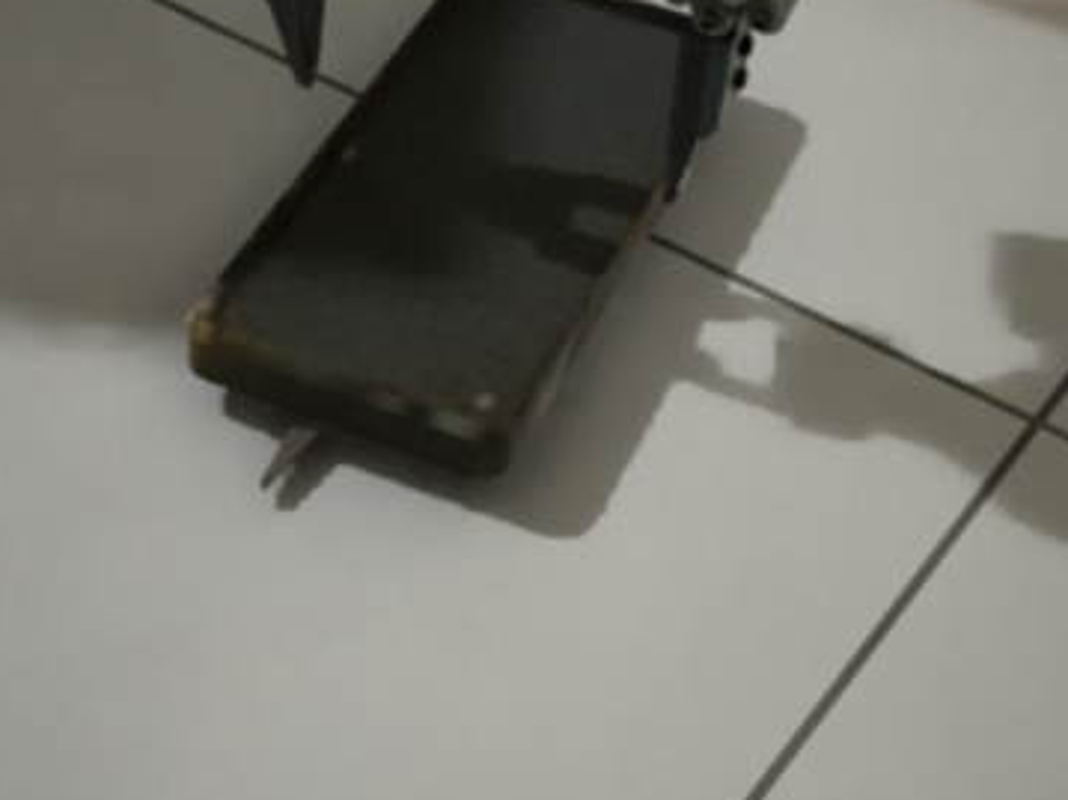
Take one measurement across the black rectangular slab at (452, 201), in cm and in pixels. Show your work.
True size ≈ 9.0 cm
Edges: (333, 129), (612, 297)
Size in the image = √((612 - 333)² + (297 - 129)²) = 326 px
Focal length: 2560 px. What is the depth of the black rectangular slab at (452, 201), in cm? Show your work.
Depth = focal length · true size / size in the image = 2560 · 9.0 / 326 = 70.7 cm
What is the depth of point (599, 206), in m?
0.67
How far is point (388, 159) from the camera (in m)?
0.67
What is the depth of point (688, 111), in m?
0.62
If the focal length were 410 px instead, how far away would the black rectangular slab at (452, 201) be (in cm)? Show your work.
Depth = focal length · true size / size in the image = 410 · 9.0 / 326 = 11.3 cm
